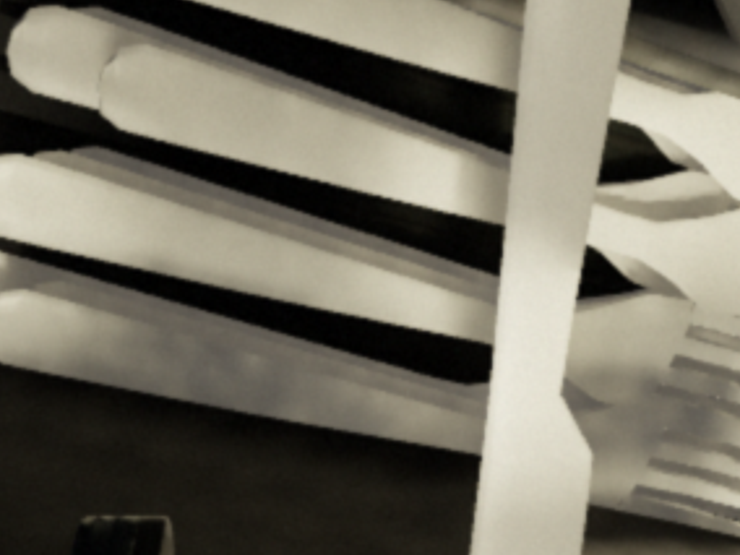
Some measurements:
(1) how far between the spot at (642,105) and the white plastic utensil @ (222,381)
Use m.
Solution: about 0.076 m
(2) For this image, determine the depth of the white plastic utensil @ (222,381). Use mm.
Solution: about 223 mm
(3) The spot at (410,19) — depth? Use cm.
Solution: about 20.3 cm
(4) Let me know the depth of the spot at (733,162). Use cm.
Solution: about 22.9 cm
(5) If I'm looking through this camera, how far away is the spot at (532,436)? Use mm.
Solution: about 188 mm
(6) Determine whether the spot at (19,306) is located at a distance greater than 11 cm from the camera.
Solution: yes
